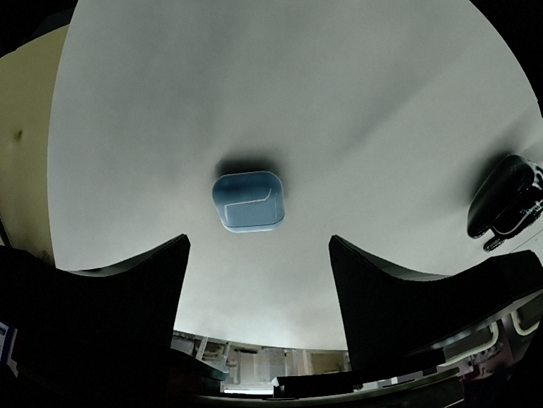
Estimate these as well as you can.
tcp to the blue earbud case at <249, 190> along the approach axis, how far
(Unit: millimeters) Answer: 21 mm.
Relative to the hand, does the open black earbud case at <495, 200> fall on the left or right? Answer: Should be right.
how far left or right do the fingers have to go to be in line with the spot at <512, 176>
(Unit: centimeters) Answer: My estimate is 18.5 cm to the right.
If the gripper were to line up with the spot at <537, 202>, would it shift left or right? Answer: Right.
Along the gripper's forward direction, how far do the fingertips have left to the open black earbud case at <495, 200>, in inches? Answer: Looks like 0.3 in.
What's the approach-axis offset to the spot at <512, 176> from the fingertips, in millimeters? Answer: 13 mm in the pointing direction.
